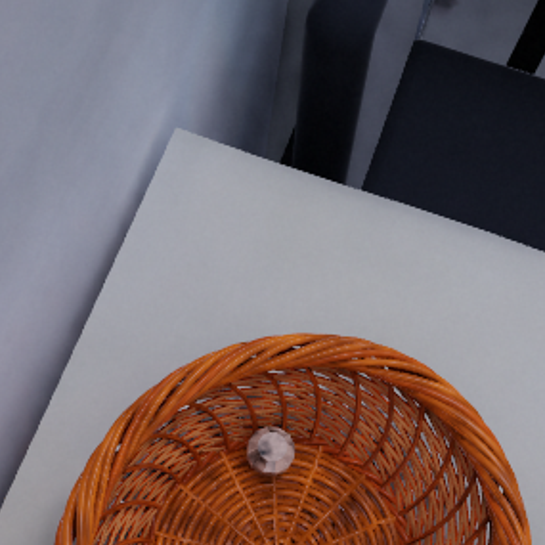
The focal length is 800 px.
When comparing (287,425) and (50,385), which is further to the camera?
(50,385)

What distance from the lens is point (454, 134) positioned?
1.114 m

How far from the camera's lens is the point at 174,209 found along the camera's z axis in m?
0.637

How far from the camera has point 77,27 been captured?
45.8 centimetres

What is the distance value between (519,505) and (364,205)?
0.917 ft

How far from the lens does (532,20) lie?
3.708ft

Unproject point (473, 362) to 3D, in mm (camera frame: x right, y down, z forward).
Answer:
(149, 68, 596)

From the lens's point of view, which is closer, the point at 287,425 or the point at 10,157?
the point at 10,157

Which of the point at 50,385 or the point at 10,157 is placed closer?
the point at 10,157

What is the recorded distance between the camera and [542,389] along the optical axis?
59.1cm

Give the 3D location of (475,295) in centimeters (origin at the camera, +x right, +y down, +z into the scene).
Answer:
(15.6, 2.0, 62.5)

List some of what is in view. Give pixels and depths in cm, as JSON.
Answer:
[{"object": "small pale ball", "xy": [272, 459], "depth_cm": 50.8}]

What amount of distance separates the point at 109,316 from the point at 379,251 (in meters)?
0.214

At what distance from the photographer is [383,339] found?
0.598 metres

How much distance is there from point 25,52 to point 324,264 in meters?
0.290

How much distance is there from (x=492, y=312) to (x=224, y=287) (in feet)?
0.674

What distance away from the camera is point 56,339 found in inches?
22.88

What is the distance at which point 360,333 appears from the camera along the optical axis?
0.599m
